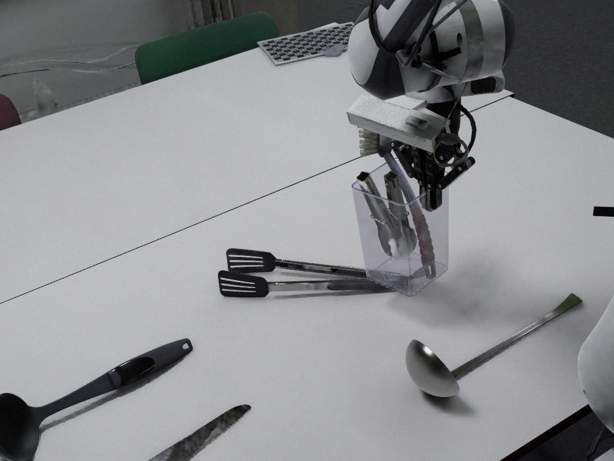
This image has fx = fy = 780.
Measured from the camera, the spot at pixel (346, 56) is 83.8 in away.
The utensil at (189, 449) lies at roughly 40.2 in from the camera.
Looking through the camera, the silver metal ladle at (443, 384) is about 39.8 in away.
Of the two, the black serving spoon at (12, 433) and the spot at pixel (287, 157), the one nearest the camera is the black serving spoon at (12, 433).
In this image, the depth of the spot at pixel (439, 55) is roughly 32.0 in.
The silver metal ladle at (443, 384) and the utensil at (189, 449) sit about 13.5 in from each other.
